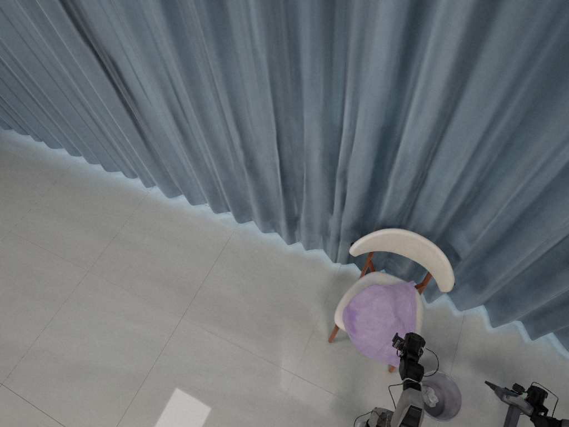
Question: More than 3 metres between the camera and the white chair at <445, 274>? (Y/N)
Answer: N.

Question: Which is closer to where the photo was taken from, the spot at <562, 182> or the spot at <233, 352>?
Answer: The spot at <562, 182>.

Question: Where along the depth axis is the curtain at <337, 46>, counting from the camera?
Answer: 1.12 metres.

